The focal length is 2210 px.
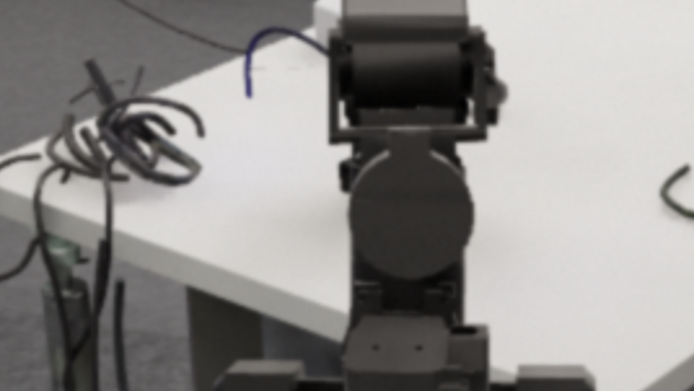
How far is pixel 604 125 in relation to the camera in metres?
1.763

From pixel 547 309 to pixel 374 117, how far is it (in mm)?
458

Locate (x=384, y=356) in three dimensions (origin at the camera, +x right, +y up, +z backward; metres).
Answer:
(0.017, -0.074, -1.026)

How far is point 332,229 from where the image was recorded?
1.597 metres

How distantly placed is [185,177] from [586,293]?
34.6cm

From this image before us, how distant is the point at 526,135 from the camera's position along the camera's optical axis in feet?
5.732

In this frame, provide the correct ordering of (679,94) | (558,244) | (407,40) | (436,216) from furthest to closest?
(679,94) > (558,244) > (407,40) > (436,216)

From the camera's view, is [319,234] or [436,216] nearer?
[436,216]

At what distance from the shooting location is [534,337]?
1436mm

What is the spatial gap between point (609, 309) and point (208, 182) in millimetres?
359

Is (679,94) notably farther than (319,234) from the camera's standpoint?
Yes

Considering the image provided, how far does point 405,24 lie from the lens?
1.064 meters

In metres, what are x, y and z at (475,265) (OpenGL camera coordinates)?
(0.089, -0.049, -1.537)

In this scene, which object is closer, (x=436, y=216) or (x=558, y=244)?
(x=436, y=216)

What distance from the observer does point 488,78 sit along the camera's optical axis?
3.492 feet

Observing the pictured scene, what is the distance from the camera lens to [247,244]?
157.6 cm

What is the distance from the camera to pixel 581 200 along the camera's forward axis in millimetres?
1632

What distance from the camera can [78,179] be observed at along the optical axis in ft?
5.539

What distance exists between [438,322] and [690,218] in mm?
582

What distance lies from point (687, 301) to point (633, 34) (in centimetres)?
52.2

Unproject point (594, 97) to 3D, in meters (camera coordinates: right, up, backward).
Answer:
(0.204, 0.081, -1.820)

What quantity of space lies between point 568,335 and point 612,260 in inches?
4.63

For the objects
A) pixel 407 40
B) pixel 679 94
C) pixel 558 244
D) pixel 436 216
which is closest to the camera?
pixel 436 216
